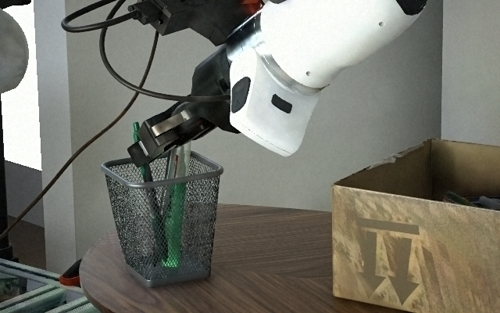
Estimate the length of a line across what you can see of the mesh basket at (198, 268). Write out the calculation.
Physical size ≈ 10.5 cm
Edge pixels: (115, 227), (217, 208)
Size in the image = √((217 - 115)² + (227 - 208)²) = 104 px
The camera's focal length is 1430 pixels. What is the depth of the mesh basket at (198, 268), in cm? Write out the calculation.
Distance = focal length · physical size / size in the image = 1430 · 10.5 / 104 = 144.4 cm
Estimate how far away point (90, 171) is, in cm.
287.3
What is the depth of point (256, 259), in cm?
144.0
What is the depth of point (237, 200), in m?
3.158
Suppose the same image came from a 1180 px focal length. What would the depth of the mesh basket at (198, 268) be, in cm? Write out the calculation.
Distance = focal length · physical size / size in the image = 1180 · 10.5 / 104 = 119.1 cm
